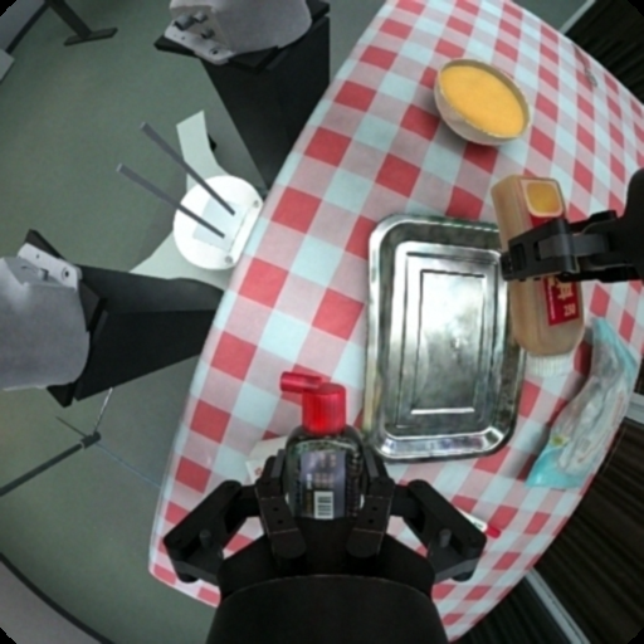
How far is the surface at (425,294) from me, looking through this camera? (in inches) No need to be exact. Roughly 12 inches.
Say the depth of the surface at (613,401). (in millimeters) Roughly 254 millimeters.
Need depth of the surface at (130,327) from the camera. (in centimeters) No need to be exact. Roughly 37 centimeters.
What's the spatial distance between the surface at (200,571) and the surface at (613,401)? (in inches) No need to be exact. Roughly 18 inches.
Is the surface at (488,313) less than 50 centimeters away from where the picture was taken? Yes.
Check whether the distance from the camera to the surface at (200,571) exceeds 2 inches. Yes.
